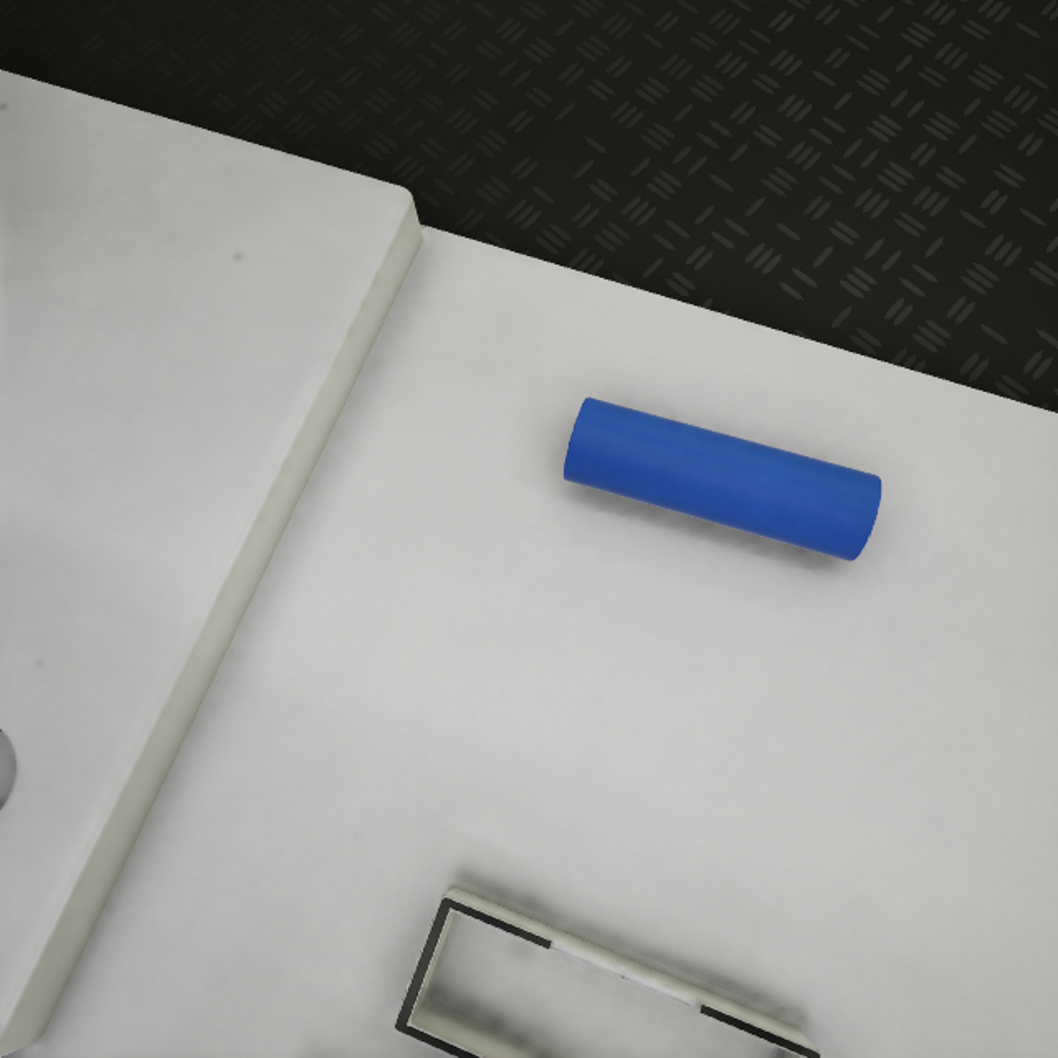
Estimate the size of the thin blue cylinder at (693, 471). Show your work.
Real span ≈ 4.9 cm
Edges: (570, 438), (874, 521)
Span in pixels = √((874 - 570)² + (521 - 438)²) = 315 px
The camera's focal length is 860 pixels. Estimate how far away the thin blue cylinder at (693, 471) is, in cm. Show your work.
Depth = focal length × real span / span in pixels = 860 × 4.9 / 315 = 13.4 cm
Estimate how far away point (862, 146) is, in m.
0.18
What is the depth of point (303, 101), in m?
0.19
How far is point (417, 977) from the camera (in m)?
0.12
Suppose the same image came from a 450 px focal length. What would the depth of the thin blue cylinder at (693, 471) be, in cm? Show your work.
Depth = focal length × real span / span in pixels = 450 × 4.9 / 315 = 7.0 cm
